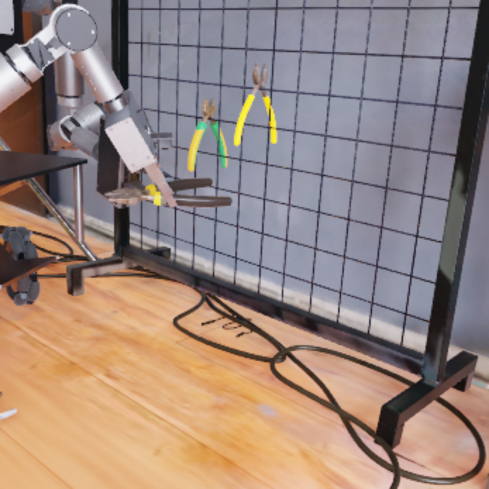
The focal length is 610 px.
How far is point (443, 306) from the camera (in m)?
0.98
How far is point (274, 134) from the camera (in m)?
1.24
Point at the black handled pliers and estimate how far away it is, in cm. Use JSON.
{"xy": [150, 195], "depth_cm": 104.5}
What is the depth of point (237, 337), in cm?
129.9
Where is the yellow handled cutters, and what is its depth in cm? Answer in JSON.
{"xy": [261, 78], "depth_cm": 116.8}
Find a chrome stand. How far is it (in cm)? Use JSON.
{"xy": [54, 209], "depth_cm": 158.3}
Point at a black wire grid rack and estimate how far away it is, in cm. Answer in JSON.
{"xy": [488, 50], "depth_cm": 85.9}
